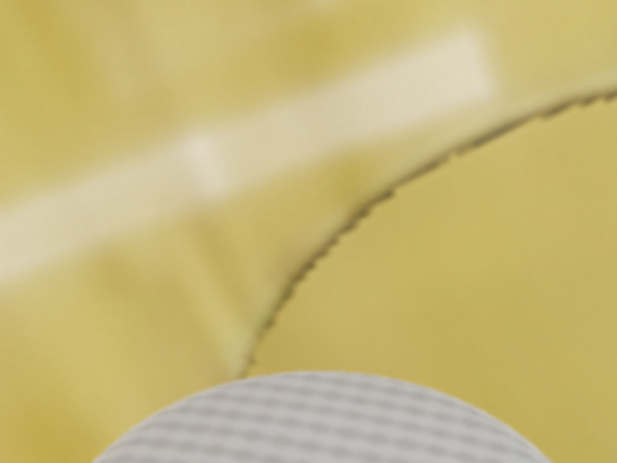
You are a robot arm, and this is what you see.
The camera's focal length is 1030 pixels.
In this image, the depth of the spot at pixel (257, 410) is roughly 0.07 m.
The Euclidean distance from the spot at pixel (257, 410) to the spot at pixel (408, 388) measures 0.01 m.
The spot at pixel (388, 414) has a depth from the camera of 0.07 m.
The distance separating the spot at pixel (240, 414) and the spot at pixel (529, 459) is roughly 0.02 m.
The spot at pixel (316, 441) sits 0.07 m from the camera.
